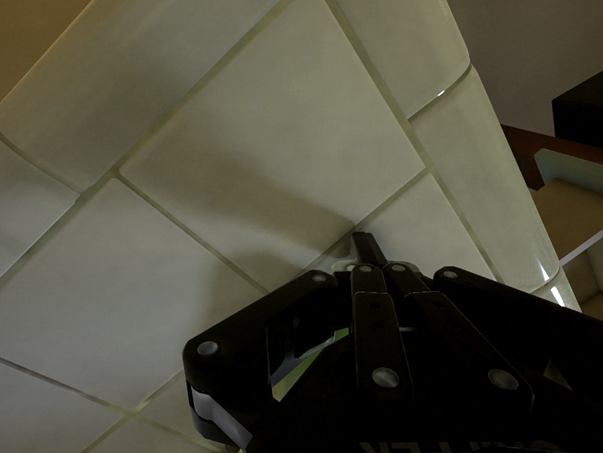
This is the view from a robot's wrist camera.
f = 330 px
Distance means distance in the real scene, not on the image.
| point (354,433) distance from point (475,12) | 1.30 meters |
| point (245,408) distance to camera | 0.08 meters |
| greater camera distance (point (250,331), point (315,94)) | Point (315,94) |
